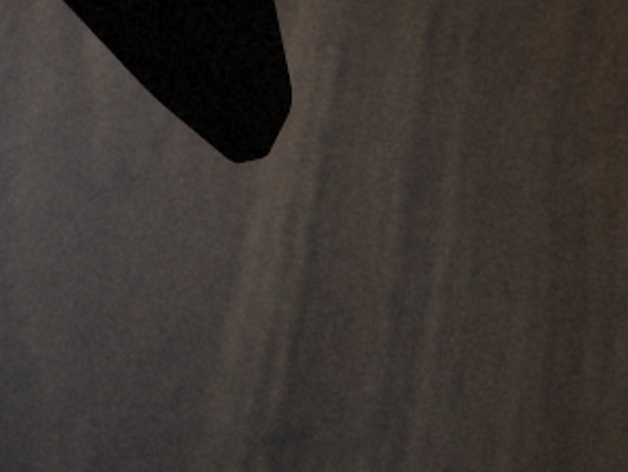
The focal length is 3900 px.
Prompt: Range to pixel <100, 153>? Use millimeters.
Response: 547 millimetres

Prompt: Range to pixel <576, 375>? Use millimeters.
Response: 520 millimetres

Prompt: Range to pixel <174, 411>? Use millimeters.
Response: 516 millimetres

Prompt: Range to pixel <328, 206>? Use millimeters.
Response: 541 millimetres

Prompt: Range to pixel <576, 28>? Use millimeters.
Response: 564 millimetres

